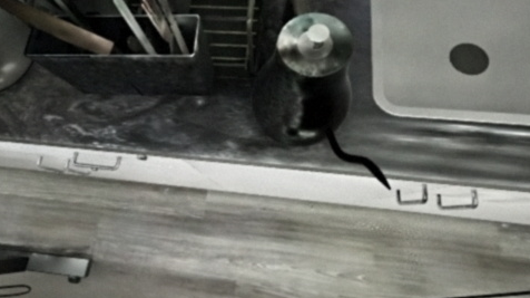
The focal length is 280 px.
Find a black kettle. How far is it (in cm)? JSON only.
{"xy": [287, 111], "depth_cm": 35.1}
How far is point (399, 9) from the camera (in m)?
0.662
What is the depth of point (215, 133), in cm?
44.6
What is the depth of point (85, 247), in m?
1.260
